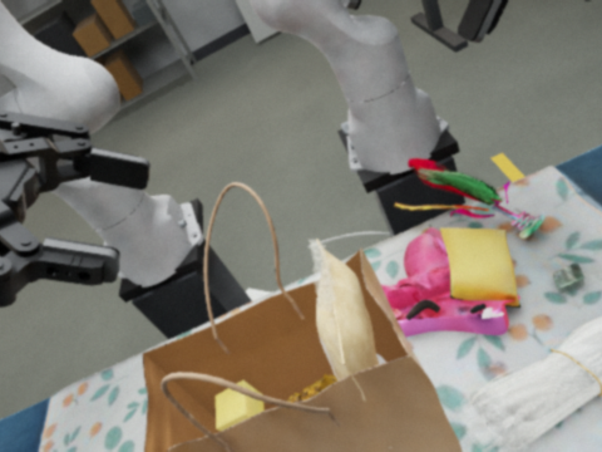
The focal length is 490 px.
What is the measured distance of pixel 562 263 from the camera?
612mm

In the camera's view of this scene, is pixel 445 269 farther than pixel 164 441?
Yes

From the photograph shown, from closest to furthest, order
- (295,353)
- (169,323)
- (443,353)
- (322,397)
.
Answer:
(322,397), (295,353), (443,353), (169,323)

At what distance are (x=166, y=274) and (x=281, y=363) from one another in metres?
0.478

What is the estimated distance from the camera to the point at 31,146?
11.58 inches

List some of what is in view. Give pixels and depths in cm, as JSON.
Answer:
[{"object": "colourful feather toy", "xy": [469, 190], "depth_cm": 65.0}, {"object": "small greenish block", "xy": [565, 279], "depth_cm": 58.0}]

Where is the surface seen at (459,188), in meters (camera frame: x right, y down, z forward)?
(0.211, -0.049, 0.658)

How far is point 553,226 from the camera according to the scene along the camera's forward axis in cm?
65.5

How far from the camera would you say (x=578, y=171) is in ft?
2.314

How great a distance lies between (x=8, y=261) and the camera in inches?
9.21

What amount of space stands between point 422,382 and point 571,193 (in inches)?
18.57

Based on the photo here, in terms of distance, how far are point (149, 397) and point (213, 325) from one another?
0.074 metres

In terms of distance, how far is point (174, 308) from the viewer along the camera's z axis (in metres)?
0.942

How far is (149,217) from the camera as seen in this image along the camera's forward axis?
859 millimetres

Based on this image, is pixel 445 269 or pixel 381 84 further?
pixel 381 84

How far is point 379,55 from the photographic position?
28.42 inches

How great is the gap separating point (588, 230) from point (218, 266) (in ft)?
2.236

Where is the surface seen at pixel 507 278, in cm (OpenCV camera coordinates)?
(24.1, 6.1, 58.0)
